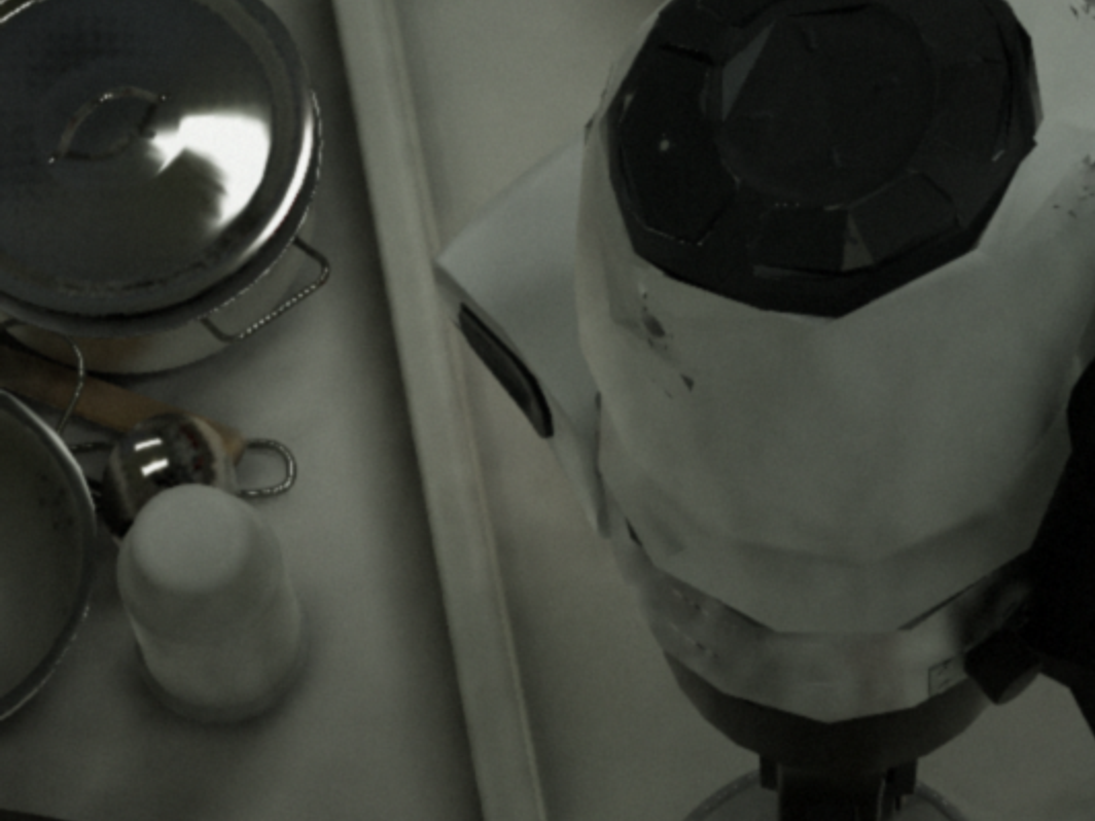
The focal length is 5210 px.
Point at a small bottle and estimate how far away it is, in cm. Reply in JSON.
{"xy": [194, 677], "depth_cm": 123.6}
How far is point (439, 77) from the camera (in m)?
1.310
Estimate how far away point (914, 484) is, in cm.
88.9
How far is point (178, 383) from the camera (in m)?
1.290
